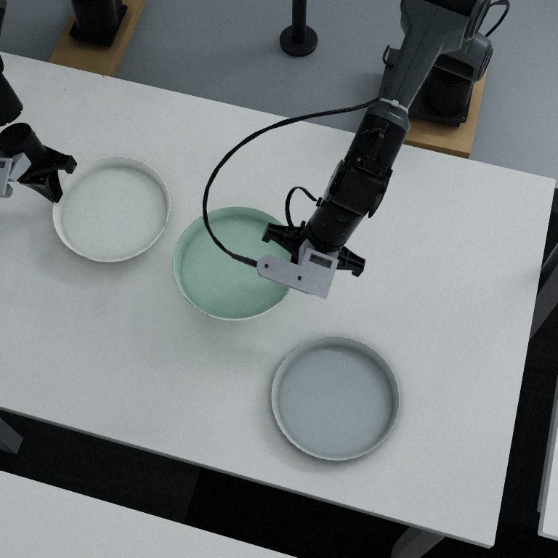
Say whether the surface at (x=410, y=556) sits closer to the lens than the grey round dish at (x=362, y=397) does. Return a boolean.
Answer: False
I'd like the distance from the camera to the white round dish at (x=101, y=208). Round it.
Answer: Around 1.3 metres
Find the distance between the surface at (x=275, y=78) and the camera. Round it.
Answer: Around 1.5 metres
Judging by depth only, is the surface at (x=158, y=276) nearer to the viewer than the surface at (x=258, y=65)? Return a boolean.
Answer: True
Guess how far the surface at (x=3, y=62) is from the lens. Round it.
Answer: Around 1.5 metres
Distance from camera to the surface at (x=138, y=65): does it exceed 3.3 metres? Return a boolean.
Answer: False
Estimate, in the real 3D scene, the distance from the white round dish at (x=101, y=208) to the grey round dish at (x=362, y=397). Round it.
Answer: Around 0.5 metres
